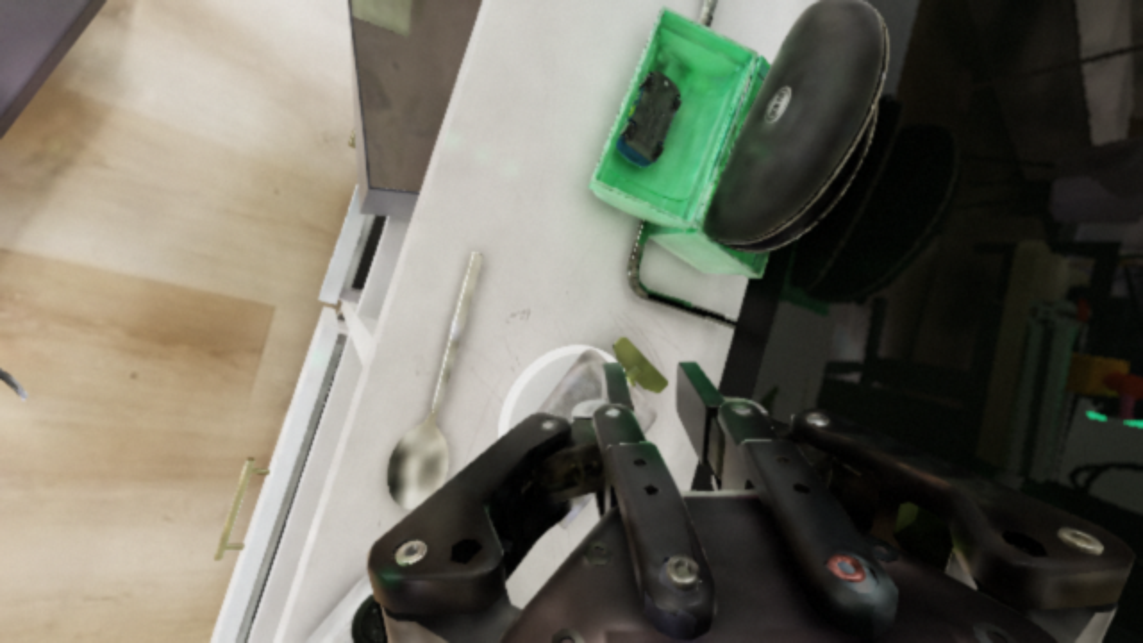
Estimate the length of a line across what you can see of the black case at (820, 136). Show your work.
Real span: about 9.0 cm
Edges: (751, 102), (864, 158)
Span in the image = sqrt((864 - 751)^2 + (158 - 102)^2) = 126 px
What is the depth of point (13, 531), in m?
0.600
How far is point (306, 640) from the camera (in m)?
0.248
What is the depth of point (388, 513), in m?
0.264
